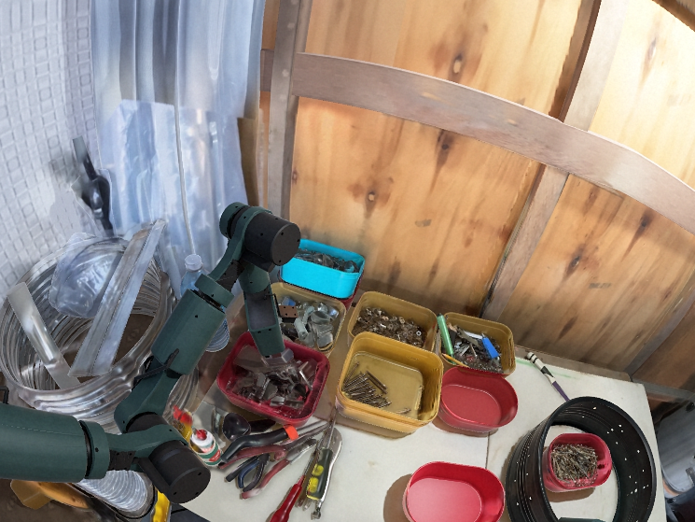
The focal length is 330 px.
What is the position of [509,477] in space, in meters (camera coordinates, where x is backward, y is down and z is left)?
(-0.516, 0.443, -0.332)

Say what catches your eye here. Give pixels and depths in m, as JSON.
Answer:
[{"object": "metal strip", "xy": [96, 345], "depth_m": 0.393}, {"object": "red tub", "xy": [435, 500], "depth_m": 0.496}, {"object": "black drum shell", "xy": [595, 424], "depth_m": 0.586}, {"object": "yellow bin", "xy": [408, 383], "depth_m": 0.668}, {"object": "yellow black screwdriver", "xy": [316, 485], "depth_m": 0.469}, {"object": "flat grey strip", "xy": [46, 344], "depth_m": 0.427}]

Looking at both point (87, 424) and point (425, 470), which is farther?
point (425, 470)

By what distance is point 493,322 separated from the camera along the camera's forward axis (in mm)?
784

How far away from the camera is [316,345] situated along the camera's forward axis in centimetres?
72.0

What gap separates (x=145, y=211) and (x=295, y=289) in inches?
16.26

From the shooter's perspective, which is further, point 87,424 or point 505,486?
point 505,486

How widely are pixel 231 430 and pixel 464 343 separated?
57.7cm

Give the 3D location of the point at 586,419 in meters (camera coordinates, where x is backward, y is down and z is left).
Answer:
(-0.599, 0.393, -0.590)

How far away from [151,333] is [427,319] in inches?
24.57

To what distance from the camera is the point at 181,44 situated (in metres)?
0.434

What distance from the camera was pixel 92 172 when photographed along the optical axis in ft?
1.729

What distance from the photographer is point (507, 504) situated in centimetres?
47.9

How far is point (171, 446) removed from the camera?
27.6 cm

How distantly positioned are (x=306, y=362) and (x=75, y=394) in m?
0.437

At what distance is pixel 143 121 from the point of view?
0.527 m

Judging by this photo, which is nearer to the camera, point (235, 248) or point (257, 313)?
point (235, 248)

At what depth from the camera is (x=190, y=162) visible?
22.09 inches
